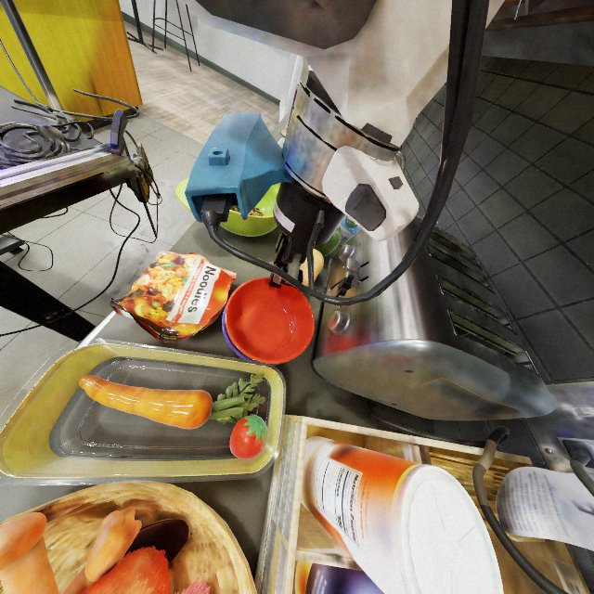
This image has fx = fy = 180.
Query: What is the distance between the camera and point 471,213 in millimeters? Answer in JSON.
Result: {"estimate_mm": 441}
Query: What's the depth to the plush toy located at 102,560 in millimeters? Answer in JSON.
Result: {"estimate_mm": 132}
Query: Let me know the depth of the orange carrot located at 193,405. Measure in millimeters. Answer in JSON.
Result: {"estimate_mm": 210}
